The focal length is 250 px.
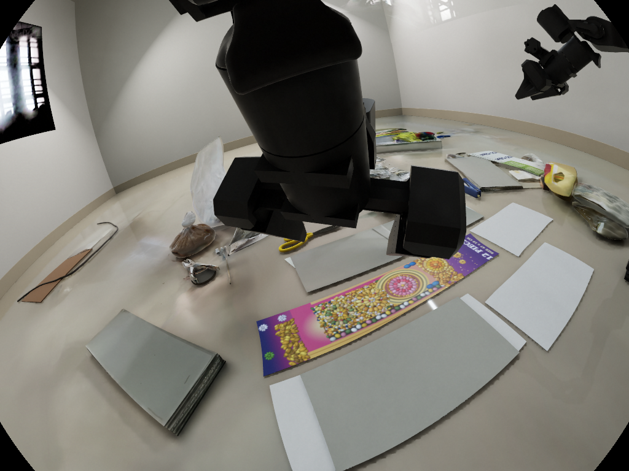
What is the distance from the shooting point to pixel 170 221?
94.2 centimetres

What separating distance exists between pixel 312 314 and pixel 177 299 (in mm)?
304

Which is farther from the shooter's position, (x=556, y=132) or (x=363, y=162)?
(x=556, y=132)

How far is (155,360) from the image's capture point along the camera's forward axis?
1.014ft

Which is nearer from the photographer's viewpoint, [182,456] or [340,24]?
[340,24]

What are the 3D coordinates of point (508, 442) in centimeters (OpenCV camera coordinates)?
(20.3, 21.7, 14.1)

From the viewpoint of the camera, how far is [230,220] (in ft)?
0.627

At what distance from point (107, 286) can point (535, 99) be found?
124.9 cm

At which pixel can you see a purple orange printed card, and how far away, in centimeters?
[304, 340], 33.9 centimeters

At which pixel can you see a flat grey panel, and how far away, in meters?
(313, 276), 0.460 meters

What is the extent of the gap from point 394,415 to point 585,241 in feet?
1.877

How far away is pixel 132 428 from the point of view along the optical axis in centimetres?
21.6

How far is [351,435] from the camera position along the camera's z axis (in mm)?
206

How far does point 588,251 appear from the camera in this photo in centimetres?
30.9

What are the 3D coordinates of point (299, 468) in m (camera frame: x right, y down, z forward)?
(-0.015, 0.241, 0.180)

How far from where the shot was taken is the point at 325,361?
303mm

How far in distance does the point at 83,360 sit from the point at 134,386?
233 mm

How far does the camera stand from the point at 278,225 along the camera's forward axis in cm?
21.4

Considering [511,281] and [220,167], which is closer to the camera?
[511,281]
